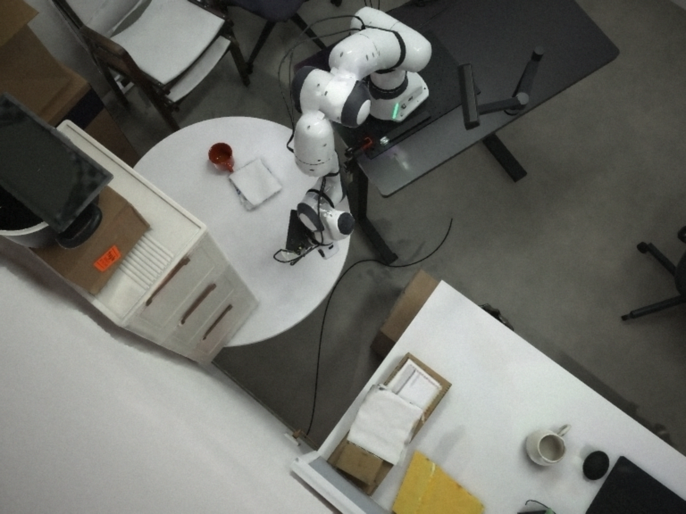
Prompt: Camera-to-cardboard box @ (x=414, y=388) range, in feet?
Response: about 6.5 ft

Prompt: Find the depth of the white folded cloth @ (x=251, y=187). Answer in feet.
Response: about 7.4 ft

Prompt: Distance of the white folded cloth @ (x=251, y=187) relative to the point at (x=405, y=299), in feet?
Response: about 2.5 ft

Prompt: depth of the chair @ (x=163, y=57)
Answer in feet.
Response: about 8.8 ft

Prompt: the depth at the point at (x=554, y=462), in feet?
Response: about 6.2 ft

